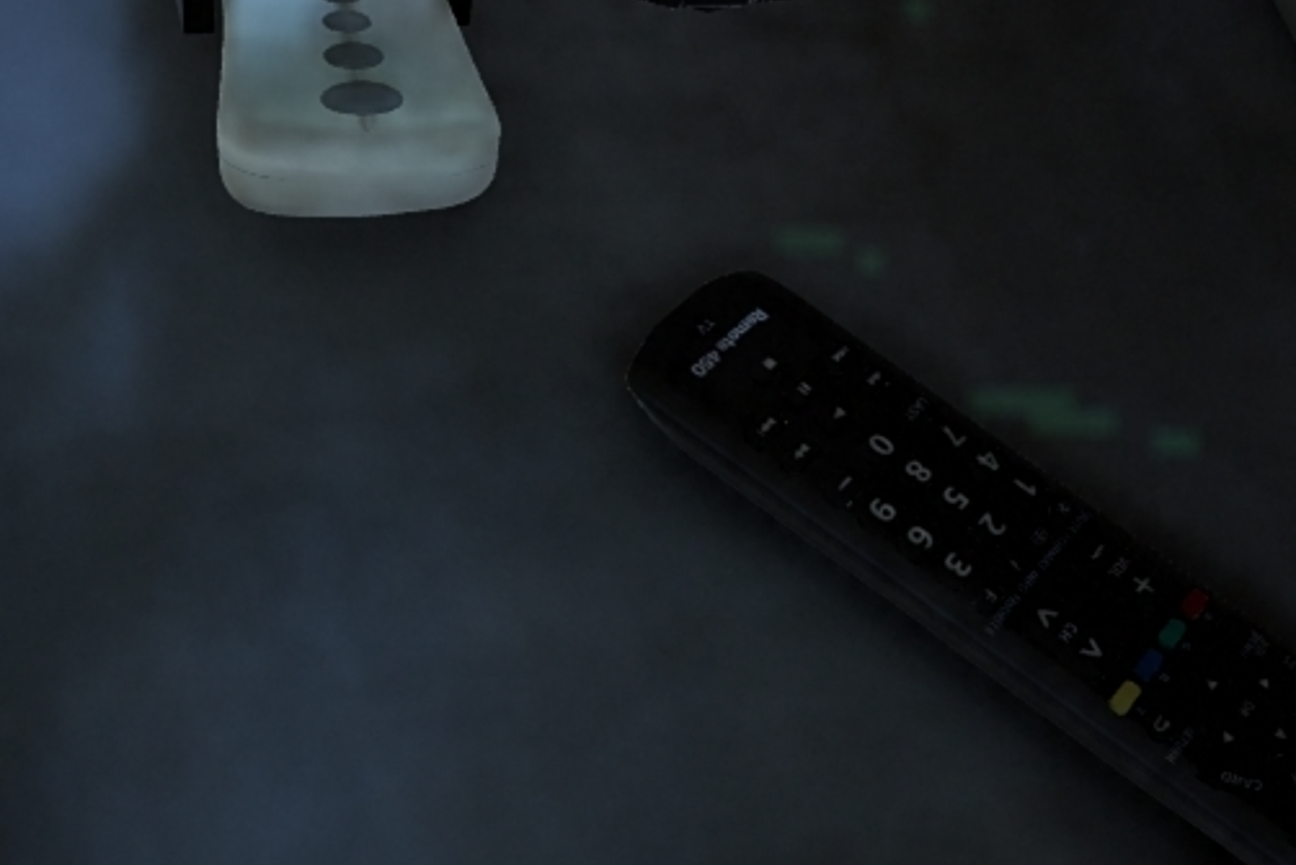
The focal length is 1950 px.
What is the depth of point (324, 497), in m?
0.434
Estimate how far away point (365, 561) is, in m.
0.429
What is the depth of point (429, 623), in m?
0.425
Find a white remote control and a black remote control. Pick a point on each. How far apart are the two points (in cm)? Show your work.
White remote control: at (329, 76), depth ~ 43.1 cm
Black remote control: at (1064, 566), depth ~ 44.3 cm
Offset in the image plane ~ 19.6 cm
Depth offset = 44.3 - 43.1 = 1.2 cm
Distance = sqrt(offset in the image plane**2 + depth offset**2) = sqrt(19.6**2 + 1.2**2) = 19.6 cm
